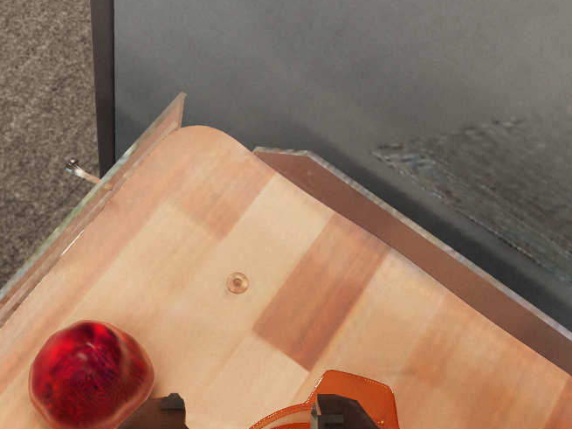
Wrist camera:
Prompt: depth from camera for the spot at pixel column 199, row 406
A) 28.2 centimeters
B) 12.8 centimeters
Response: A) 28.2 centimeters

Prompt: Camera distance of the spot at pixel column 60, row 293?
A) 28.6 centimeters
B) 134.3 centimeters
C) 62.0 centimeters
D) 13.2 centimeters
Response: A) 28.6 centimeters

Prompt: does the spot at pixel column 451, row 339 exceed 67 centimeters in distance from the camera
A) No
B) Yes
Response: A) No

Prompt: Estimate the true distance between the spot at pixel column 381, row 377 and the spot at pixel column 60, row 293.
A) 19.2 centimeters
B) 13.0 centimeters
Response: B) 13.0 centimeters

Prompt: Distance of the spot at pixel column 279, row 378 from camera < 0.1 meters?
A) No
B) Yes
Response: A) No

